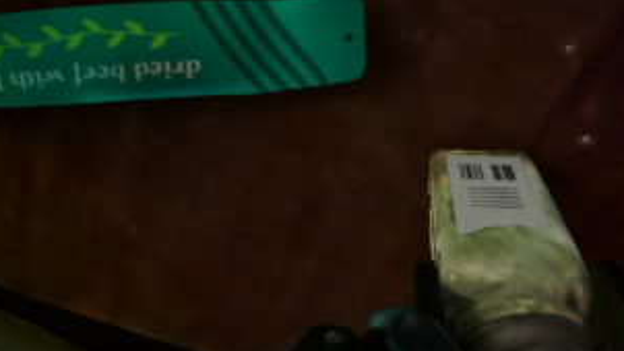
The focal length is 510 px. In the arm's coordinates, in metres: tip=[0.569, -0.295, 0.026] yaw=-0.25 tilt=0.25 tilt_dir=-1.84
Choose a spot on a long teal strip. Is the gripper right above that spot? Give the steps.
Long teal strip: pixel (50, 44)
Spot straight below the gripper: (484, 186)
Gap right in the image ≈ -0.165 m
Gap up in the image ≈ 0.068 m
Image right, in the arm's axes = (cos(yaw), sin(yaw)) = (cos(-0.25), sin(-0.25)) = (0.969, -0.247)
Image up, in the arm's axes = (-sin(yaw), cos(yaw)) = (0.247, 0.969)
Move = gap right × image right + gap up × image up = -0.165 × (0.969, -0.247) + 0.068 × (0.247, 0.969) = (-0.143, 0.107) m
Goal = tip + move = (0.569, -0.295) + (-0.143, 0.107) = (0.426, -0.188) m
Length of the move = √((-0.143)² + 0.107²) = 0.179 m
Lined up (within 0.02 m)? 0.179 ≥ 0.02, so no
